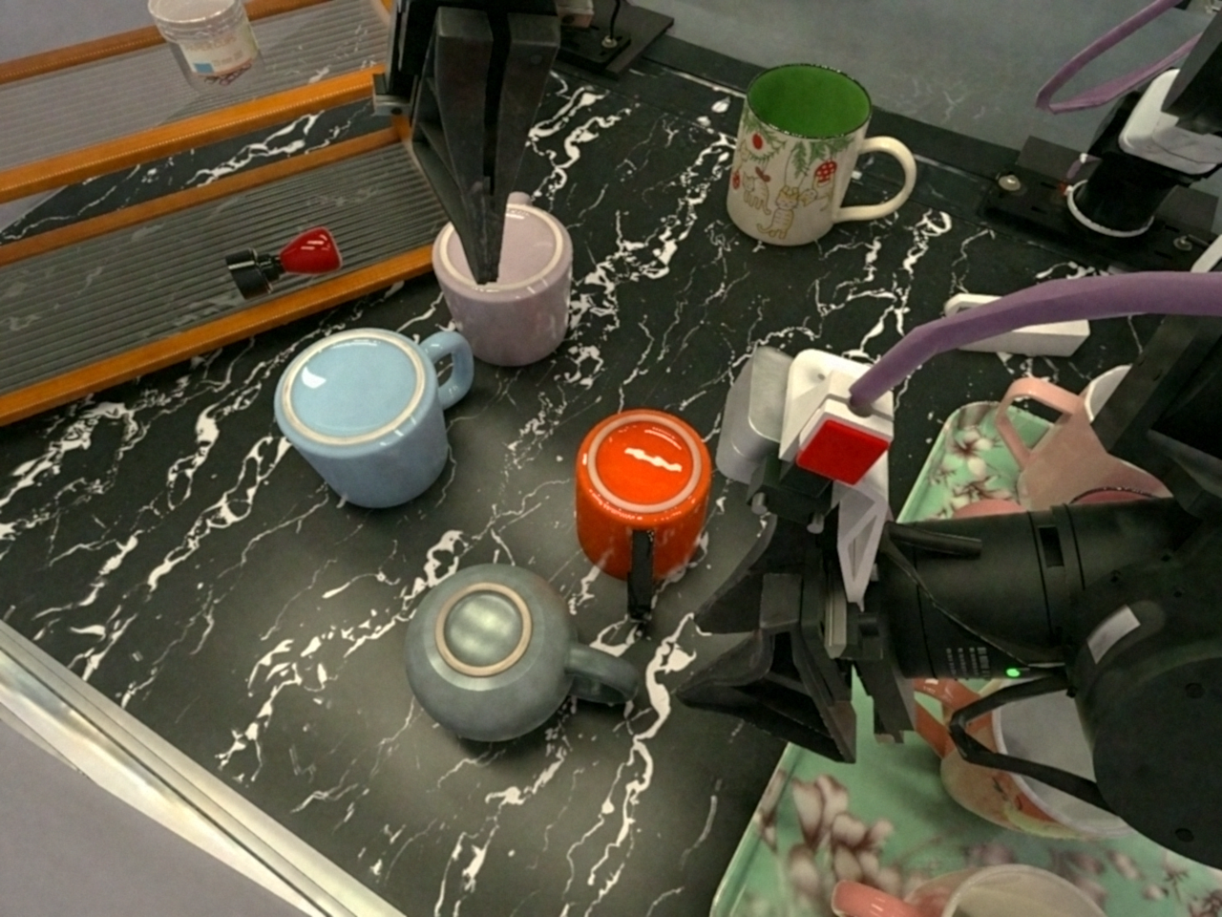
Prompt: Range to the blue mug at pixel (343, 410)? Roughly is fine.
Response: 19 in.

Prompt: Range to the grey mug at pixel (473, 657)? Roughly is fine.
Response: 15 in.

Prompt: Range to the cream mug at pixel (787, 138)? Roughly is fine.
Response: 23 in.

